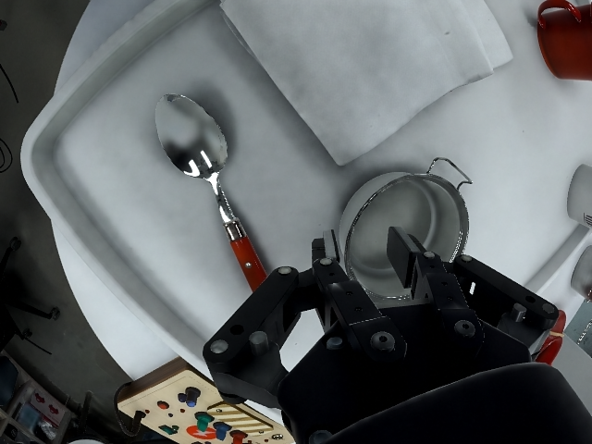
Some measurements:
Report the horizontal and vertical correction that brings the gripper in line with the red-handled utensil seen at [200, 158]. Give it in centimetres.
left by 10.4, up by 4.8

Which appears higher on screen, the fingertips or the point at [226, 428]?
the fingertips

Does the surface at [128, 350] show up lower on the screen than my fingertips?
yes

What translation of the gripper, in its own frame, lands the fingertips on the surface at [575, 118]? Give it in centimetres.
right by 30.8, up by 11.9, forward by 9.0

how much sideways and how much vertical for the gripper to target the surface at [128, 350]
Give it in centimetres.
left by 21.6, down by 13.6

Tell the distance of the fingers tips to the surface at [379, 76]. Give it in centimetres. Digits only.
10.7

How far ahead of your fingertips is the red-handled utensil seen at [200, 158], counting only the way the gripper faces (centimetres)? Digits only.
2.5

